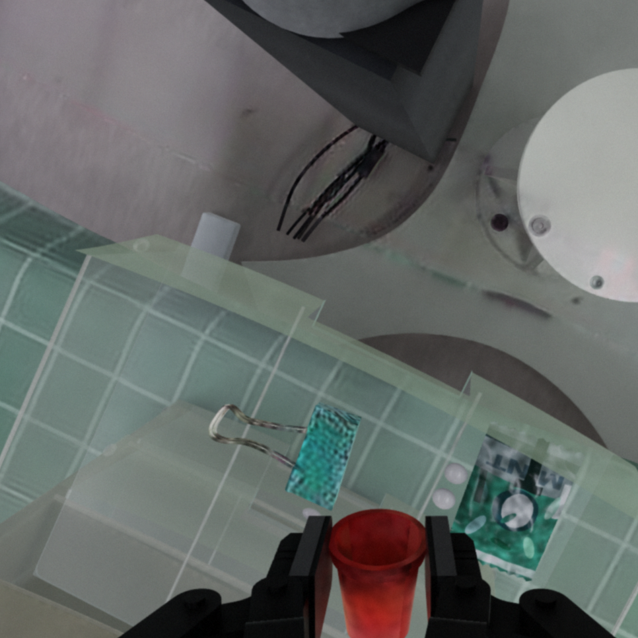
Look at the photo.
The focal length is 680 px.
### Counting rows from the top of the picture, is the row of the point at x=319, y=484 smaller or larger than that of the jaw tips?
Smaller.

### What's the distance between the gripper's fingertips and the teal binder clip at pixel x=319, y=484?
Around 6.1 centimeters.

